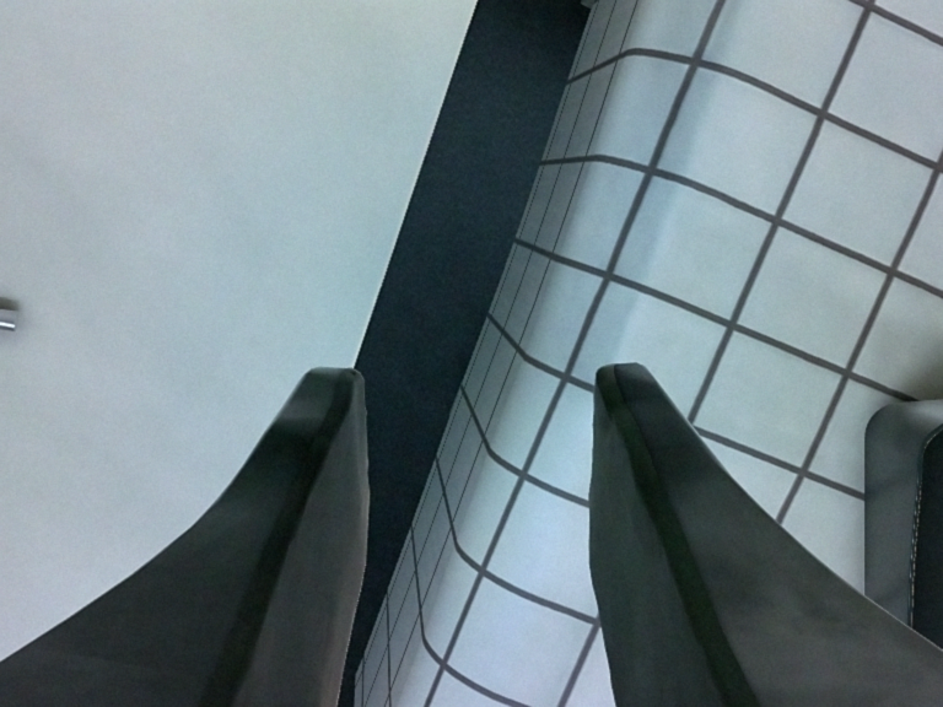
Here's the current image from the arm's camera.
How far in front of the tool tip does the surface at (65,174) sit along the approach axis, ignoring sideways offset? Answer: 21.3 cm.
Along the approach direction, how far must the gripper still advance to reach the surface at (125,484)? Answer: 16.9 cm.
if the hand moves 44 cm straight ahead, does it still fall short of the surface at (253,330)
Return a boolean. Answer: False
I need to center on the surface at (125,484). Shift left or right? Answer: Left.
For alignment with the surface at (253,330), what lateral step should the arm take? Answer: Left by 7.4 cm.
Estimate how far the surface at (65,174) sits to the left or right of the gripper tips. Answer: Left by 13.3 cm.
